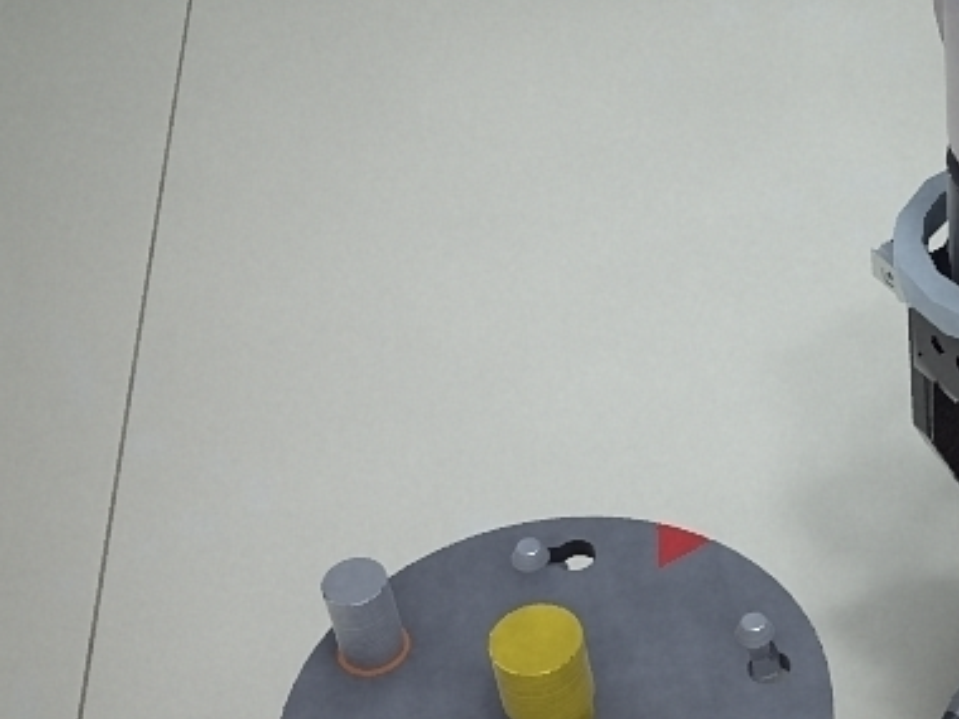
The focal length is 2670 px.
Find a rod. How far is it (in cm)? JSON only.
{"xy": [374, 637], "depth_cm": 64.6}
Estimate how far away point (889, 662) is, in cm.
80.1
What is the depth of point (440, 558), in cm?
68.0
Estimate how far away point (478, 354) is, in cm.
91.5
